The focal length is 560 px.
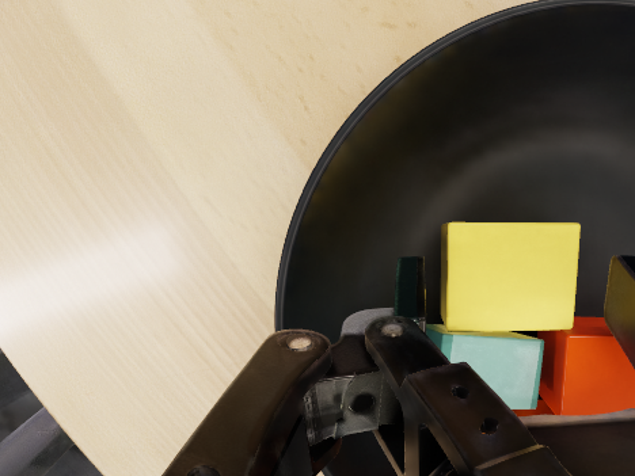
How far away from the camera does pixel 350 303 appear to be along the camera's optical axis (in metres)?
0.172

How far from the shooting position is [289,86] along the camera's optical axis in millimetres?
189

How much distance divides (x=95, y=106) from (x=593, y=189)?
185mm

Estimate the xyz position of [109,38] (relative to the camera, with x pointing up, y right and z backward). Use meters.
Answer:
(0.074, -0.082, -0.196)

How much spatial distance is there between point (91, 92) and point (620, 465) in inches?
8.14

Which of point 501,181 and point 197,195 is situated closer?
point 501,181

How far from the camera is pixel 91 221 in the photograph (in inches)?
8.29

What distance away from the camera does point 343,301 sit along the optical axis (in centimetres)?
16.9

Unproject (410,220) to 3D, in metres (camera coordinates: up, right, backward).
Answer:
(0.006, 0.030, -0.182)

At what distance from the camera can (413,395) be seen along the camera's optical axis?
87 millimetres

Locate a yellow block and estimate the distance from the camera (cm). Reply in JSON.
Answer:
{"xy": [478, 269], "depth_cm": 15.4}

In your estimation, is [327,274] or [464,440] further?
[327,274]

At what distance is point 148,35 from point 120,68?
1.6 centimetres

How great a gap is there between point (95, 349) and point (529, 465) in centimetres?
19.9

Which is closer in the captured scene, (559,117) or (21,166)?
(559,117)

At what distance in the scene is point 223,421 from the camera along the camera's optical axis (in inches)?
3.46

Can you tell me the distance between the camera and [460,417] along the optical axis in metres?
0.078

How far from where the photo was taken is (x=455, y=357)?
0.155 meters
